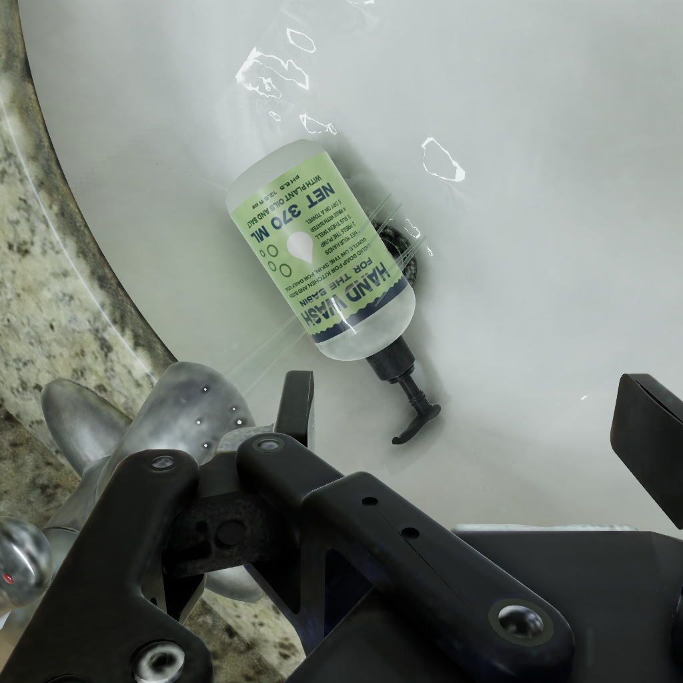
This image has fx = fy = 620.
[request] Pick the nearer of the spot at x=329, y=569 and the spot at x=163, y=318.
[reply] The spot at x=329, y=569.
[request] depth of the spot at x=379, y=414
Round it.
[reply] Approximately 41 cm.
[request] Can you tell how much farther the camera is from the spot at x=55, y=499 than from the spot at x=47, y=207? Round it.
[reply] Approximately 6 cm.
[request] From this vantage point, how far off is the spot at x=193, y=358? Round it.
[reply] Approximately 37 cm.
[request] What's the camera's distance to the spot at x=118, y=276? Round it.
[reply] Approximately 35 cm.
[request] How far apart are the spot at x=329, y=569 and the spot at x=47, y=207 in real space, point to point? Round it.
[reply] Approximately 26 cm.
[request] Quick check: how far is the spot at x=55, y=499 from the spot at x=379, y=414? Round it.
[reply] Approximately 20 cm.
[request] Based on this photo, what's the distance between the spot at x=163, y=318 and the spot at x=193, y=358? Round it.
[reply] Approximately 3 cm.
